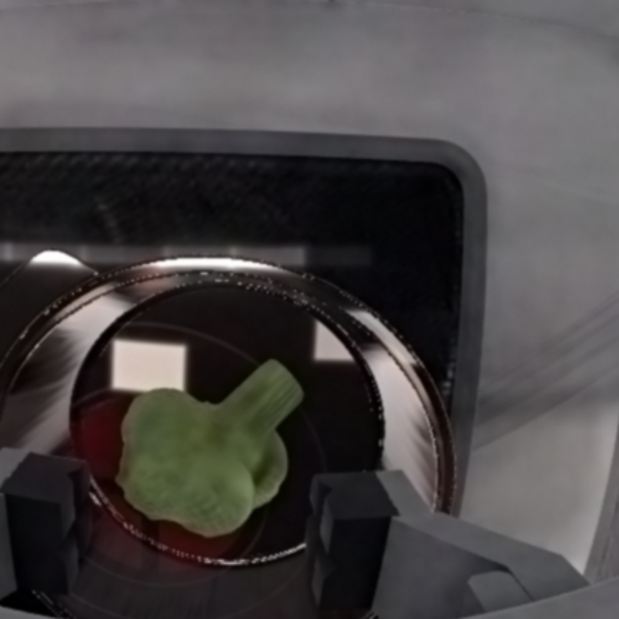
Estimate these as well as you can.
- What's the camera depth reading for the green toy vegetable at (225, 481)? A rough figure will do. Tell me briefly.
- It's roughly 9 cm from the lens.
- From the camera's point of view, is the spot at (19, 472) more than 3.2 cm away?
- Yep
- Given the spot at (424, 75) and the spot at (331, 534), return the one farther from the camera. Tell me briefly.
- The spot at (424, 75) is farther.
